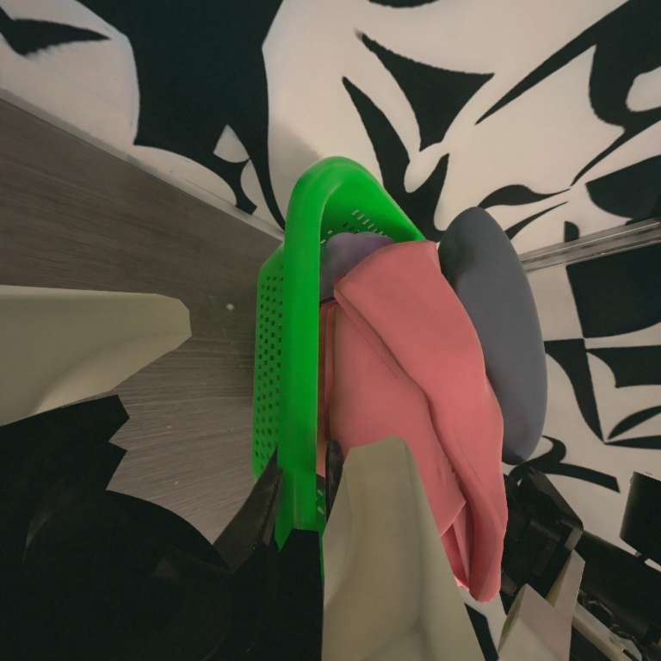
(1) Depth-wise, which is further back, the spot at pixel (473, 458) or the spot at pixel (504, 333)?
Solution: The spot at pixel (504, 333).
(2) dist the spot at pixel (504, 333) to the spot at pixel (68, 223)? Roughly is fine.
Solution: 34 cm.
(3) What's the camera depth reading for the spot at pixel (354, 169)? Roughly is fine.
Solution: 12 cm.
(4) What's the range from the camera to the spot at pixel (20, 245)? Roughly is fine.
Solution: 14 cm.
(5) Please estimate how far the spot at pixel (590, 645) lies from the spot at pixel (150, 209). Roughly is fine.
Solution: 42 cm.
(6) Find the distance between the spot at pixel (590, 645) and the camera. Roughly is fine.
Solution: 11 cm.
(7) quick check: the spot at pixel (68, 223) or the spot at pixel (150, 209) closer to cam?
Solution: The spot at pixel (68, 223).
